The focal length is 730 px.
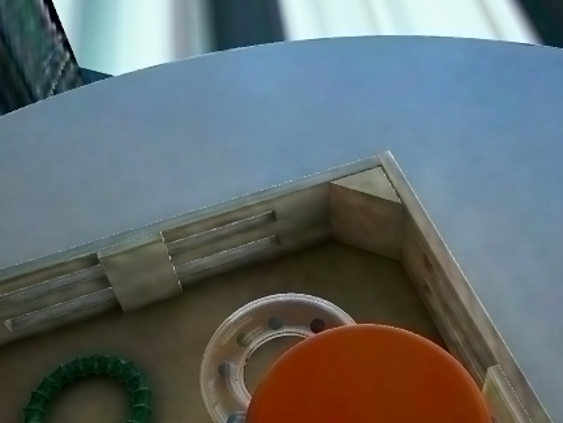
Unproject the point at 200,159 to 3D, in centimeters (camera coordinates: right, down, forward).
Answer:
(-5.2, -3.3, 47.8)

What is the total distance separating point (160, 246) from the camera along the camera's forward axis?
0.37m

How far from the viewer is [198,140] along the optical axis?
0.49 m

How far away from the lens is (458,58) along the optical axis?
1.707 feet

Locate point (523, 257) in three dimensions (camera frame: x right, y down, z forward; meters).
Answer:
(0.136, 0.026, 0.404)

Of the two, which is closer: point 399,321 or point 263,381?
point 263,381

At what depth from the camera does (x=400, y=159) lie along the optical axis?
0.46m

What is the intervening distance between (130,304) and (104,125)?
0.16 m

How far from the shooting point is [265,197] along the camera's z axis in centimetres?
38.0

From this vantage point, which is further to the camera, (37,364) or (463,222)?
(463,222)

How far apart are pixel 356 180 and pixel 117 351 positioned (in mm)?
152

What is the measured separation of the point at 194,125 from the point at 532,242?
0.764 ft

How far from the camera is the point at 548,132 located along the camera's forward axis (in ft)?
1.52

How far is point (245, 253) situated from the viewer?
1.338 feet

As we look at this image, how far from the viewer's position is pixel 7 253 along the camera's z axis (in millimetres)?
444

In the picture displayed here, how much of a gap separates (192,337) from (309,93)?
0.20 m

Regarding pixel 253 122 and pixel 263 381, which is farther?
pixel 253 122
